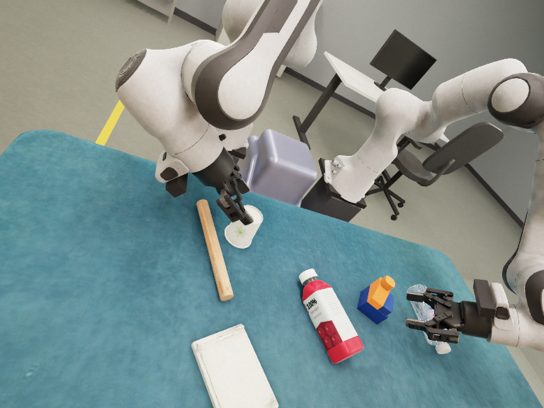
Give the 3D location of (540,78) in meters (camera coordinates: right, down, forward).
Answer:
(0.526, -0.245, 0.594)

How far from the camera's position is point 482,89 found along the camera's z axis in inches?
28.44

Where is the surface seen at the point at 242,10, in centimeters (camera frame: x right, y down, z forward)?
(-6.6, -43.4, 68.1)

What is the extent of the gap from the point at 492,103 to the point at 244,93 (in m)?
0.578

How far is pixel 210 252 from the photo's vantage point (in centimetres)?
63.1

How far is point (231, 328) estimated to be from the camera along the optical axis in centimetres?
55.0

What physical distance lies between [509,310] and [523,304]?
0.178ft

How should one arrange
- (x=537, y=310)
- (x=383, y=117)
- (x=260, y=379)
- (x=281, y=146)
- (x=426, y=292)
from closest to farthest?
(x=260, y=379), (x=537, y=310), (x=426, y=292), (x=383, y=117), (x=281, y=146)

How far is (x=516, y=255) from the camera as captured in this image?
71.9cm

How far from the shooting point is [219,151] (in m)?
0.510

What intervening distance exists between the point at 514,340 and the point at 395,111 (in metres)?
0.622

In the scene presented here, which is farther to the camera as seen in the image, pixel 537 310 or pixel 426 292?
pixel 426 292

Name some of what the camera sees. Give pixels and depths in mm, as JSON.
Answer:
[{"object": "white rectangular slab", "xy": [224, 353], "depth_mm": 514}, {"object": "red bottle", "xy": [338, 343], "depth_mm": 599}, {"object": "blue toy block", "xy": [382, 316], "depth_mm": 740}, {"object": "orange toy block", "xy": [377, 288], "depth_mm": 740}, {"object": "wooden stick", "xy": [215, 261], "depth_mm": 614}]

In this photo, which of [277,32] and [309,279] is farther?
[309,279]

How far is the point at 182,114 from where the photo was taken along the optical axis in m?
0.445

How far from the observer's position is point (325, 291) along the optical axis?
66.2cm

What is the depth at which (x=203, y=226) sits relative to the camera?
0.669 meters

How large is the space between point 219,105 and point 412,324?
63.5cm
